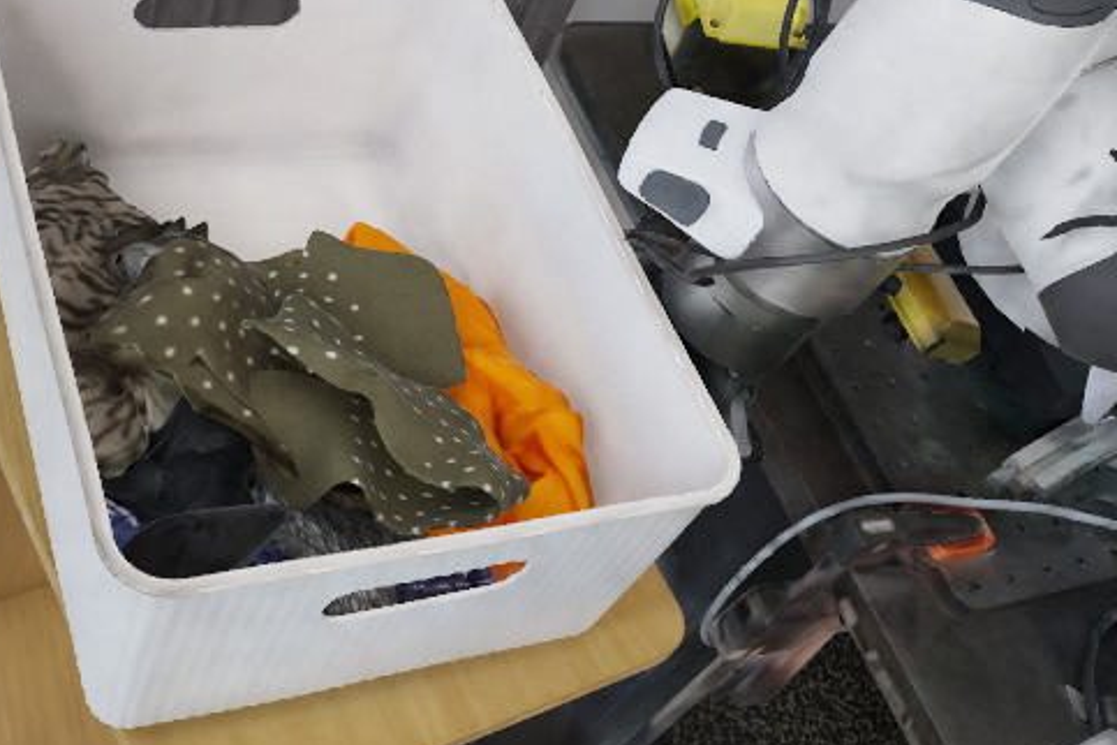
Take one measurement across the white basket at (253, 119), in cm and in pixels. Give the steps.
True span ≈ 30.5 cm
Opposite edges: (9, 343), (614, 216)
Span in pixels = √((614 − 9)² + (343 − 216)²) = 618 px
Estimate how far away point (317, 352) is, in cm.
65.3
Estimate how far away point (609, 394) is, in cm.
72.2
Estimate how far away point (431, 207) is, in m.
0.888
